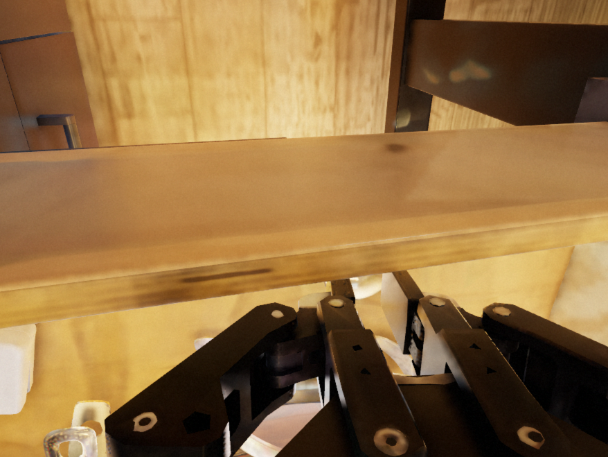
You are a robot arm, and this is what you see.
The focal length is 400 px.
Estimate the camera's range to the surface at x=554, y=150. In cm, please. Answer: That's 18.7 centimetres.
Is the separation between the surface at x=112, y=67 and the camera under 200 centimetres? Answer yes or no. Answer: yes
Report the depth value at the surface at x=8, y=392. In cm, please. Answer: Estimated at 18.7 centimetres.
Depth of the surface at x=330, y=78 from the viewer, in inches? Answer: Around 30.3 inches.
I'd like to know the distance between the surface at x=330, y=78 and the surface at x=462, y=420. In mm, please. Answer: About 762 millimetres, straight-line.
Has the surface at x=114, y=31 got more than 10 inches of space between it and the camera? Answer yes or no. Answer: yes
